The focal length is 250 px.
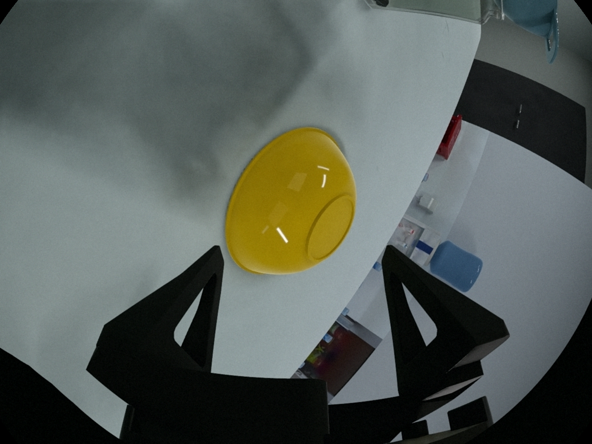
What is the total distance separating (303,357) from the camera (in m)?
0.548

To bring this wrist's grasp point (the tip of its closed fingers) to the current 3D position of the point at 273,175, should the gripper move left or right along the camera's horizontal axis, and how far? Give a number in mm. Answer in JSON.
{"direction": "left", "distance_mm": 20}

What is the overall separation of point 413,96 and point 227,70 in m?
0.320

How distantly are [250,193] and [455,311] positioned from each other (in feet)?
0.471

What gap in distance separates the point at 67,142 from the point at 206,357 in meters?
0.125

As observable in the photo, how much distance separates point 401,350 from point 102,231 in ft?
0.567

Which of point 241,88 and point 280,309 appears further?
point 280,309

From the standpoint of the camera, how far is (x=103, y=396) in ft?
0.481

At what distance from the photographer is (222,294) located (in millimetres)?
217

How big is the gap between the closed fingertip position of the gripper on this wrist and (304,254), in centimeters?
6.7

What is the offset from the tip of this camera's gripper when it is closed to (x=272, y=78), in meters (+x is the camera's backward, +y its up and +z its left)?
(-0.018, 0.115, 0.020)

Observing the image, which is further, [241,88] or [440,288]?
[241,88]

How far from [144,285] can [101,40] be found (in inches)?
6.10

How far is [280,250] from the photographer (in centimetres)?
18.4

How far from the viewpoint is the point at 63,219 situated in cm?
8.9

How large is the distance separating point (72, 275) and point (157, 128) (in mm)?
104

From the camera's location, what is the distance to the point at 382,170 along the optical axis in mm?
352

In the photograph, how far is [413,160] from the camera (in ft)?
1.480

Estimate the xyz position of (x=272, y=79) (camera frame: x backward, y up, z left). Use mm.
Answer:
(-148, 98, 16)

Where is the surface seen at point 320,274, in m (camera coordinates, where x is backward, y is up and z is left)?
(-0.361, -0.080, -0.037)

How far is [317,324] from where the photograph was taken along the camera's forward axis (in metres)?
0.481

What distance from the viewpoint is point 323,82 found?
182 mm

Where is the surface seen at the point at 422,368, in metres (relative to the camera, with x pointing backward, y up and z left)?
(-0.079, -0.060, -0.052)

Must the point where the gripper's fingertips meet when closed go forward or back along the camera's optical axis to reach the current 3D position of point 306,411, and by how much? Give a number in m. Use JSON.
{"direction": "back", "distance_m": 0.086}

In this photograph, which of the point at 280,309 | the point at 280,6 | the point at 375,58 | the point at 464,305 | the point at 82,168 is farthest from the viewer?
the point at 280,309

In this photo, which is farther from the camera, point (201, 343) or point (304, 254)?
point (304, 254)

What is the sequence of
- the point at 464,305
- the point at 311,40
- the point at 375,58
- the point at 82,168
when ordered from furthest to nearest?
the point at 375,58 > the point at 311,40 > the point at 82,168 > the point at 464,305
